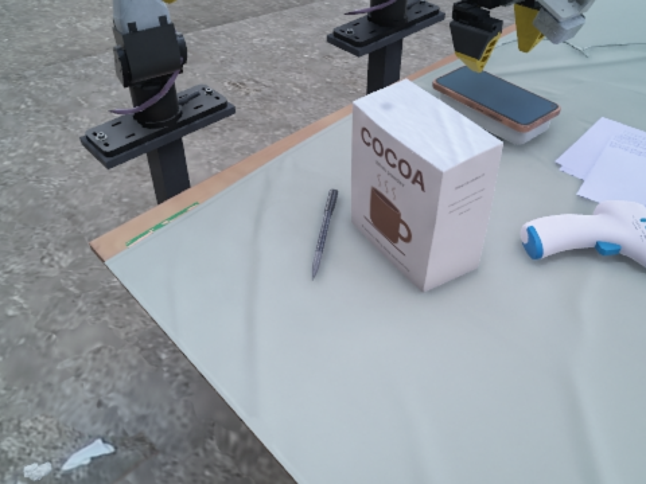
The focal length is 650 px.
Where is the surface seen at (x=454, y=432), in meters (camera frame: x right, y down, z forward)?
(0.112, 0.163, 0.565)

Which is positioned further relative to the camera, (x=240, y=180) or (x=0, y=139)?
(x=0, y=139)

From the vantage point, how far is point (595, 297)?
2.207 ft

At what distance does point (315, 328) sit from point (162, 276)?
18.6cm

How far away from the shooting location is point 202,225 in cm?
76.7

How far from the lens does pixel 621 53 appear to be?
41.59 inches

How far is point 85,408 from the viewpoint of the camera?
1.13m

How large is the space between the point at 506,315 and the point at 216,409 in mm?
656

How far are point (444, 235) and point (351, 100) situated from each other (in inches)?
63.75

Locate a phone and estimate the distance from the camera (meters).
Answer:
(494,93), 0.896 meters

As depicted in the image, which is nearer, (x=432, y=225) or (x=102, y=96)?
(x=432, y=225)

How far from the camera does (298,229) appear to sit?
0.76 metres

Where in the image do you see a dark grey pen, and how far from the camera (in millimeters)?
(325, 226), 745 millimeters

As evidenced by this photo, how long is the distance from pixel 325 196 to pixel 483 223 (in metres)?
0.21

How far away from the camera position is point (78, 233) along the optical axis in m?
1.52

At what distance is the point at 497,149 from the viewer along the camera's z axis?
592mm

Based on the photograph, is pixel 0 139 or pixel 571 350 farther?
pixel 0 139

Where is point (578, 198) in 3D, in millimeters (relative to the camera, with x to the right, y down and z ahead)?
(300, -52, 789)

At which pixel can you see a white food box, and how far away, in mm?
[397, 207], 652 mm

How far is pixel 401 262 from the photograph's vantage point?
27.18 inches
